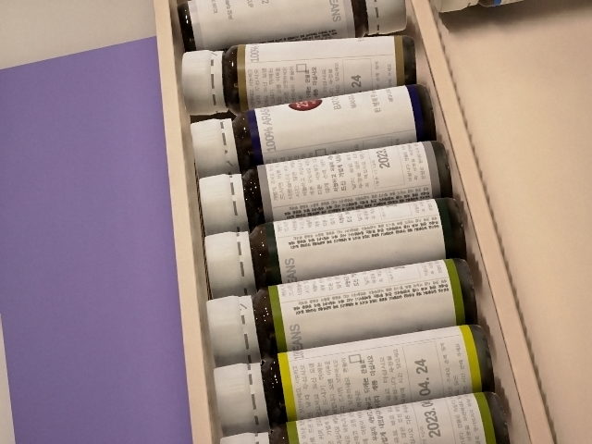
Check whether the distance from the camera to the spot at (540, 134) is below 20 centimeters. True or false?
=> False
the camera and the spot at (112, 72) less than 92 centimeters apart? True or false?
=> True
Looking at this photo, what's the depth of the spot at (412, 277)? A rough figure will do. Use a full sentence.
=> Relative to the camera, the spot at (412, 277) sits at a depth of 45 centimeters.
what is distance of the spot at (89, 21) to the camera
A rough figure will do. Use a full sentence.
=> Relative to the camera, the spot at (89, 21) sits at a depth of 57 centimeters.
